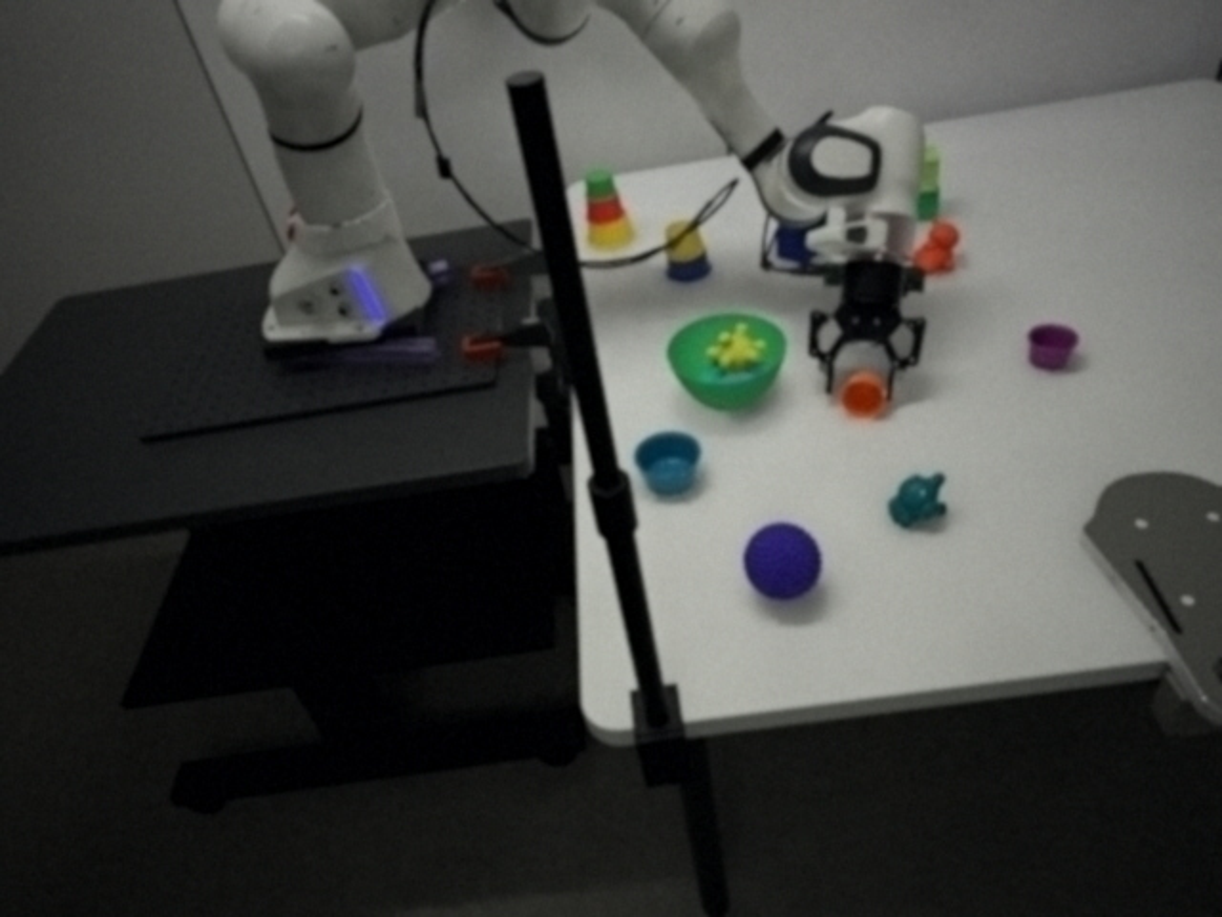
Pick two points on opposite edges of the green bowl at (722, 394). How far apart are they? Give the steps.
Real size: about 15.2 cm
Edge pixels: (668, 362), (782, 362)
Apparent size = 782 - 668 = 114 px
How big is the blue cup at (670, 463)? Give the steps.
Real size: about 8.2 cm
Edge pixels: (633, 463), (698, 463)
Apparent size = 698 - 633 = 65 px
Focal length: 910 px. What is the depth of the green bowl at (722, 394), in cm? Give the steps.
Distance from the camera = focal length * real size / apparent size = 910 * 15.2 / 114 = 121.3 cm
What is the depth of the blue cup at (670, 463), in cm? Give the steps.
Distance from the camera = focal length * real size / apparent size = 910 * 8.2 / 65 = 114.8 cm
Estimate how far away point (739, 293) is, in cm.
139.5
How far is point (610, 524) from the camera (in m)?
0.66
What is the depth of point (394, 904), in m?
1.43
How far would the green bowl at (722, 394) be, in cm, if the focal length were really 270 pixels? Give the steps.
Distance from the camera = focal length * real size / apparent size = 270 * 15.2 / 114 = 36.0 cm
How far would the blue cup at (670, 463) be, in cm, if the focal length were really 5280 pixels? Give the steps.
Distance from the camera = focal length * real size / apparent size = 5280 * 8.2 / 65 = 666.1 cm
